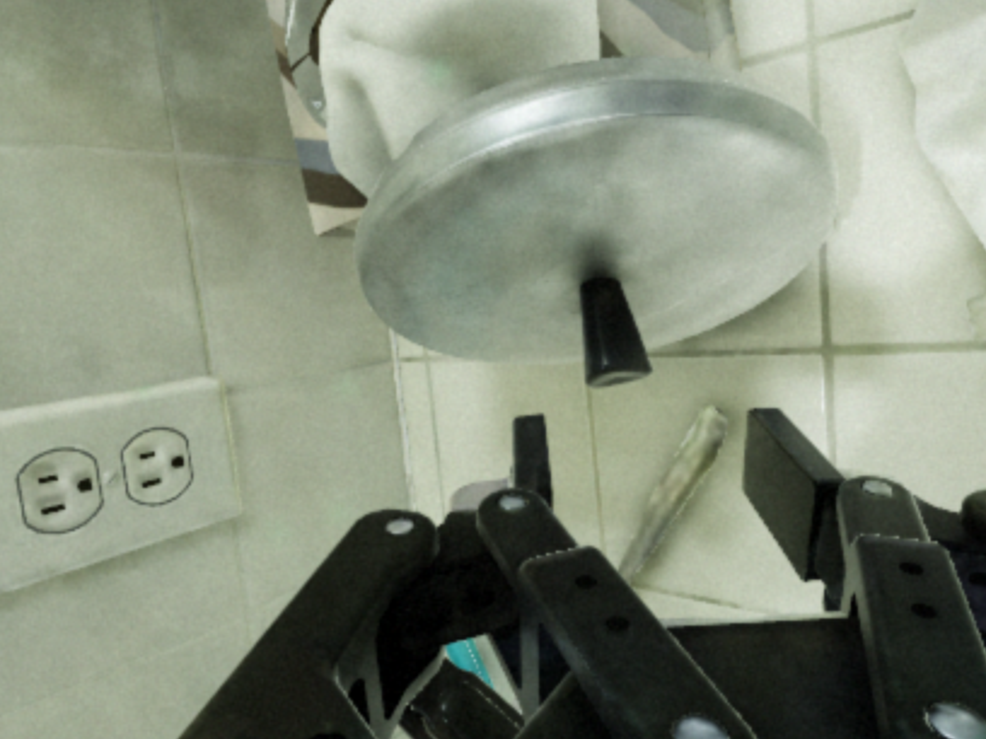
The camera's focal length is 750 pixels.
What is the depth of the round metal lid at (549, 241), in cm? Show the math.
Actual span ≈ 14.3 cm
Opposite edges: (404, 337), (777, 92)
Apparent span = √((777 - 404)² + (337 - 92)²) = 446 px
Distance from the camera = focal length · actual span / apparent span = 750 · 14.3 / 446 = 24.0 cm
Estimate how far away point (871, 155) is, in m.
0.260
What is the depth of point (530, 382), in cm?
37.6
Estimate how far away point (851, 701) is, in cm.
8.6
